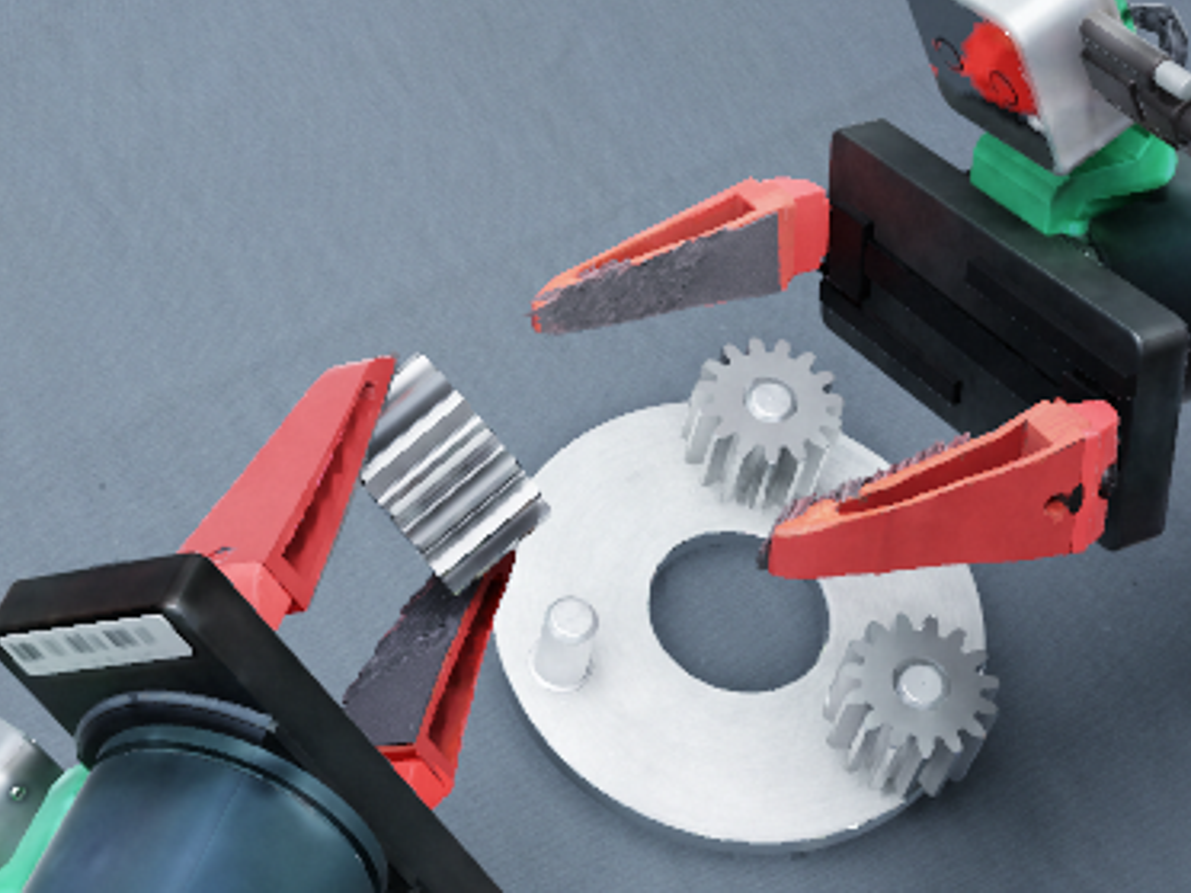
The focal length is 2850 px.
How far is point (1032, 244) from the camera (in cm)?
58.1
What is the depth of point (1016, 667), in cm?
79.1
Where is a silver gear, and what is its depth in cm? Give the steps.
Location: (462, 532)
Edge pixels: (384, 409), (507, 553)
Size in the image = √((507 − 384)² + (553 − 409)²) = 189 px
Real size ≈ 3.8 cm
Distance from the camera = focal length × real size / size in the image = 2850 × 3.8 / 189 = 57.3 cm
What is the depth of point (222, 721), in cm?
49.2
